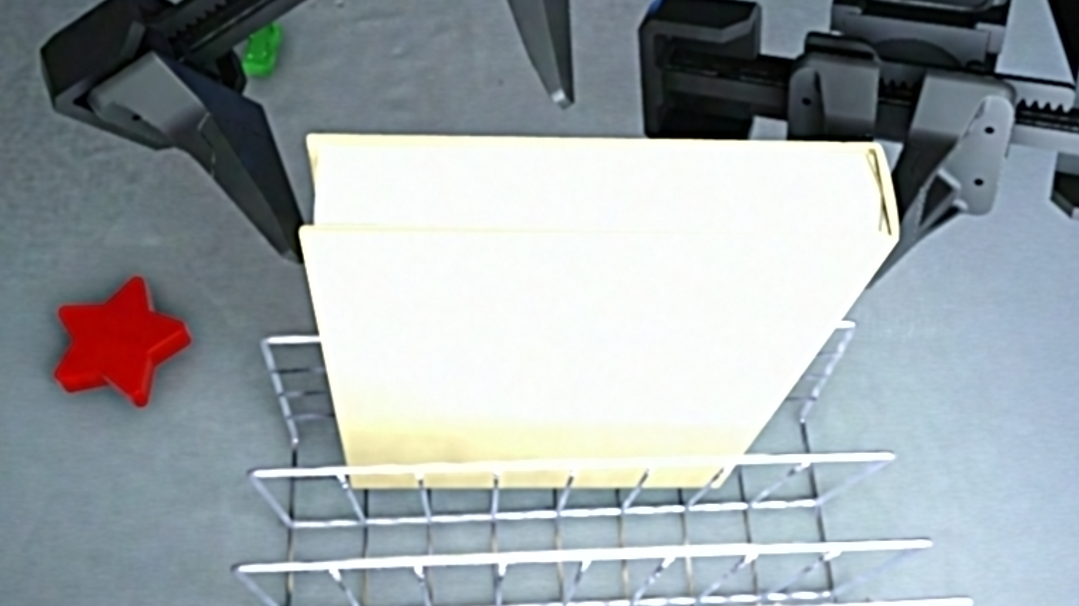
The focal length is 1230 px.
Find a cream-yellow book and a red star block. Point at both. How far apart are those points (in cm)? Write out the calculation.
Cream-yellow book: pixel (737, 263), depth ≈ 34.8 cm
Red star block: pixel (128, 321), depth ≈ 58.5 cm
Offset across the image ≈ 25.0 cm
Depth offset = 58.5 - 34.8 = 23.7 cm
Distance = √(offset across the image² + depth offset²) = √(25.0² + 23.7²) = 34.4 cm
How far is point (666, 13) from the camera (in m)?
0.44
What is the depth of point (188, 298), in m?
0.61
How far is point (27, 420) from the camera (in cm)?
57.7
